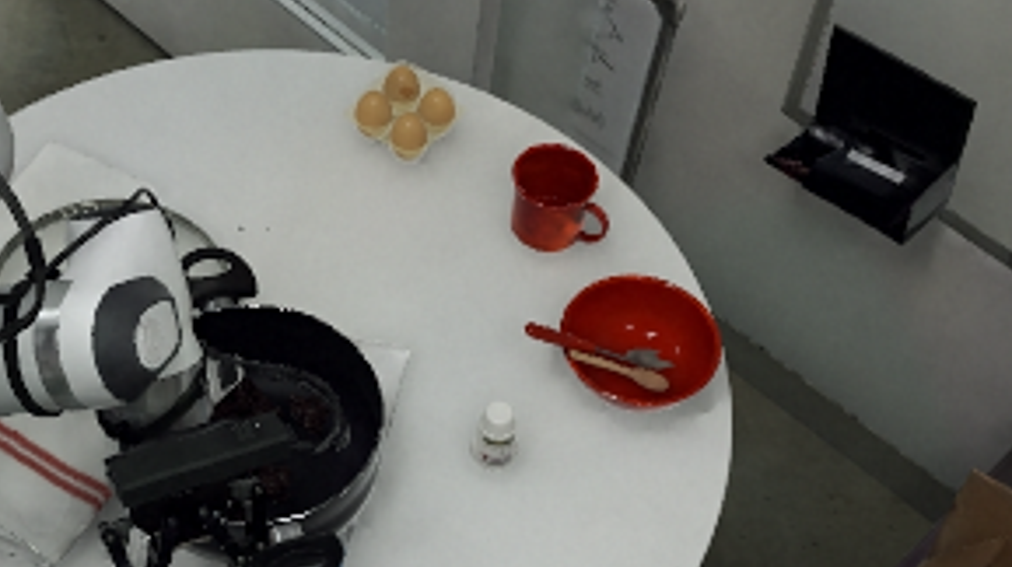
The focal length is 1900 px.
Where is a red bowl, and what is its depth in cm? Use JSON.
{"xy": [625, 299], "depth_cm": 193.6}
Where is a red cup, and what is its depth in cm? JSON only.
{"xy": [551, 176], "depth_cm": 202.5}
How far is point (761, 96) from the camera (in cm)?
243.7
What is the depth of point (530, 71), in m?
2.698
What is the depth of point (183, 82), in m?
2.109
